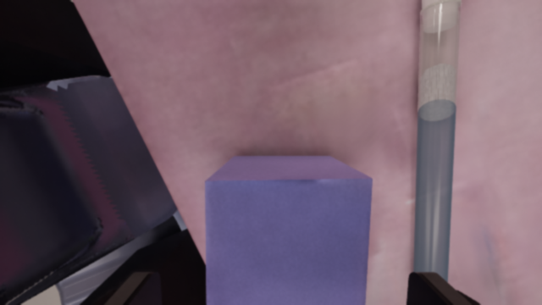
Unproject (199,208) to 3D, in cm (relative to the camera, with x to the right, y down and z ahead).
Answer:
(-5.2, 4.1, 16.9)

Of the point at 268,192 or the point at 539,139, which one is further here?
the point at 539,139

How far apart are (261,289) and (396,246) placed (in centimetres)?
12.1

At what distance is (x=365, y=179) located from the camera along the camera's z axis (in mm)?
93

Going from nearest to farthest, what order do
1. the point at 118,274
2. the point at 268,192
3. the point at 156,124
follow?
the point at 268,192 < the point at 156,124 < the point at 118,274

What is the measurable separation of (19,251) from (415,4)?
1.280 ft

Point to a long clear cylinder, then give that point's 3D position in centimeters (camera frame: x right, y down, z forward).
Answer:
(432, 232), at (10.4, 5.2, 15.0)

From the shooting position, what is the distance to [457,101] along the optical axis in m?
0.158

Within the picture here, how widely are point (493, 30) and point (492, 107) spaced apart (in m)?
0.049

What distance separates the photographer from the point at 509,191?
0.165 metres

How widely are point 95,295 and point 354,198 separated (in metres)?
0.478

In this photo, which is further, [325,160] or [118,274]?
[118,274]

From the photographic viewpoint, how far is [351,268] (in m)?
0.098

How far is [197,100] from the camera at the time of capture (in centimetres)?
15.9

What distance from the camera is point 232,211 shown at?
0.095 metres

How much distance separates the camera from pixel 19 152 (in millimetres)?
258

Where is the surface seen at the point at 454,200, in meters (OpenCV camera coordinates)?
(0.131, 0.034, 0.166)

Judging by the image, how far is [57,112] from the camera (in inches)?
12.36
